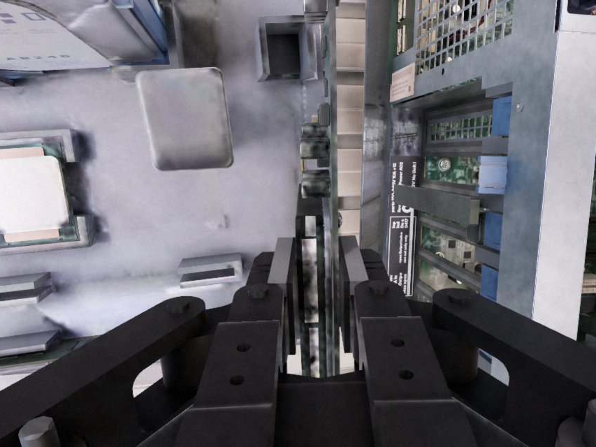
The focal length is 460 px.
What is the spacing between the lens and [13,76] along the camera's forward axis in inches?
10.08

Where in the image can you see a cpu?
(17, 184)

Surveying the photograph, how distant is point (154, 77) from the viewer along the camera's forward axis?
144mm

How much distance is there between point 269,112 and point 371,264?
0.552ft

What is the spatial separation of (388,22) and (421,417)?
25.7 cm

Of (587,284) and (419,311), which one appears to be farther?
(587,284)

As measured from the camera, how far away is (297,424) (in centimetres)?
7.4

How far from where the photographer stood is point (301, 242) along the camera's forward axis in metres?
0.14

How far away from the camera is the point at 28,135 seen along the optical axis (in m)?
0.26

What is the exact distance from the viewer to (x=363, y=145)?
0.917 ft

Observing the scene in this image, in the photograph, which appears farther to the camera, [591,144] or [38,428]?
[591,144]

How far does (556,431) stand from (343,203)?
0.23 m

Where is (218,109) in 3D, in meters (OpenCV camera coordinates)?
(-0.025, -0.036, 0.148)

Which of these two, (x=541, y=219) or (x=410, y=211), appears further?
(x=410, y=211)

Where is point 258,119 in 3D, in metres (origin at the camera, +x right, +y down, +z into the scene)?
(-0.024, -0.063, 0.282)

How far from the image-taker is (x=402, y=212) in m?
0.28

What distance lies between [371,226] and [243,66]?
0.12 meters

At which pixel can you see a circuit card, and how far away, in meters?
(321,290), 0.140 meters

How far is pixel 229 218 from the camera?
0.29 m
